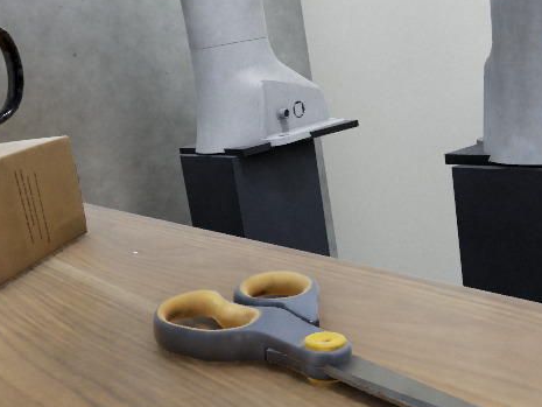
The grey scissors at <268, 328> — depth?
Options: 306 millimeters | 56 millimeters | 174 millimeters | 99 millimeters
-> 306 millimeters
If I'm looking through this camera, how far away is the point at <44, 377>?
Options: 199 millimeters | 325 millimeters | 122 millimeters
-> 325 millimeters
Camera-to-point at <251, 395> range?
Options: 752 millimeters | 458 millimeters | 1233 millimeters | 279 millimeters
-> 279 millimeters
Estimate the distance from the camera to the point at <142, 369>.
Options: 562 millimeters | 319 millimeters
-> 319 millimeters
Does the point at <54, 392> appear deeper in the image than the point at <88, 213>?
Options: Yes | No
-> No
